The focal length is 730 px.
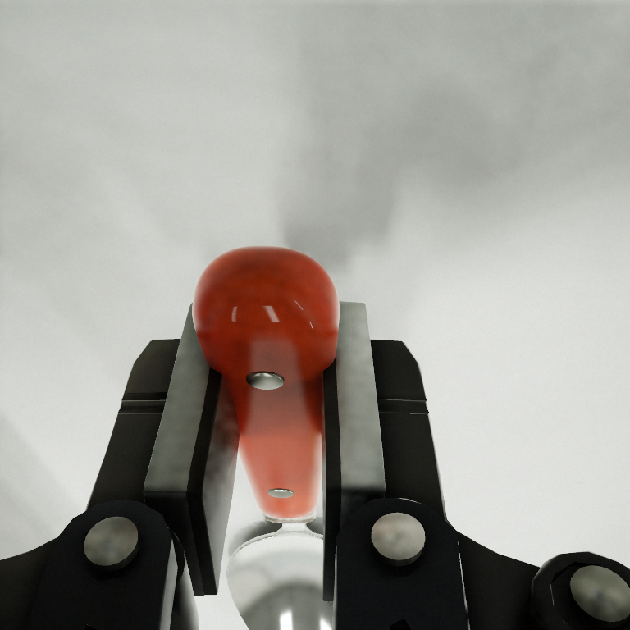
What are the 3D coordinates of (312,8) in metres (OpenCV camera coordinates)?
(0.000, -0.041, 0.099)

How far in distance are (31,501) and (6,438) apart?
2.7cm

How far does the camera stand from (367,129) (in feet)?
0.370

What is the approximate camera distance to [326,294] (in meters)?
0.085

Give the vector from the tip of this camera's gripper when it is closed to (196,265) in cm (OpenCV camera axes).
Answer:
(-1.5, -1.5, 1.8)

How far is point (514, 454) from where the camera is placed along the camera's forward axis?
0.591 feet

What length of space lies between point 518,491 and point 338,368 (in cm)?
11.8

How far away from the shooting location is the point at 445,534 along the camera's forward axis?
74mm

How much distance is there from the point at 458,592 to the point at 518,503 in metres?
0.138

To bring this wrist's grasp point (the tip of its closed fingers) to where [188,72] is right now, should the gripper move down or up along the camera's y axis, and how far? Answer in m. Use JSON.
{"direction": "up", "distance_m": 0.041}

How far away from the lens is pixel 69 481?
0.622 feet

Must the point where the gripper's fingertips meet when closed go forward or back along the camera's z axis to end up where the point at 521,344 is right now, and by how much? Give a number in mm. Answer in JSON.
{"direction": "forward", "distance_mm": 34}

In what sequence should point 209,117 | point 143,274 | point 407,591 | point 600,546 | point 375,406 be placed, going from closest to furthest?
point 407,591 → point 375,406 → point 209,117 → point 143,274 → point 600,546

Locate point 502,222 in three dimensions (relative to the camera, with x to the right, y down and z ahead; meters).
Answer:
(0.032, -0.016, 0.126)

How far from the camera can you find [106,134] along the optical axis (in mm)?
113

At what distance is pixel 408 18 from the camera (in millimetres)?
100

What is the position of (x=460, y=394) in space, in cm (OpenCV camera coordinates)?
(3.2, 1.8, 16.2)

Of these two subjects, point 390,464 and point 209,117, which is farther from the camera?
point 209,117

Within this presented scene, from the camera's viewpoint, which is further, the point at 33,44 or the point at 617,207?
the point at 617,207

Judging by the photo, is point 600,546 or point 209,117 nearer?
point 209,117

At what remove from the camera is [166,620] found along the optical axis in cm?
6.9

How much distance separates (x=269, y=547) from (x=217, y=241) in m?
0.116

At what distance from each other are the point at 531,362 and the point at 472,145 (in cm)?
5.7

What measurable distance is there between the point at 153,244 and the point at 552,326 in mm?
79

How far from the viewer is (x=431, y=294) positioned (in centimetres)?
13.9

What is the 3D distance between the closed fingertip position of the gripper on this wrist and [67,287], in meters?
0.047

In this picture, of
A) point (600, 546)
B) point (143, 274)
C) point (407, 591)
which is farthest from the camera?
point (600, 546)
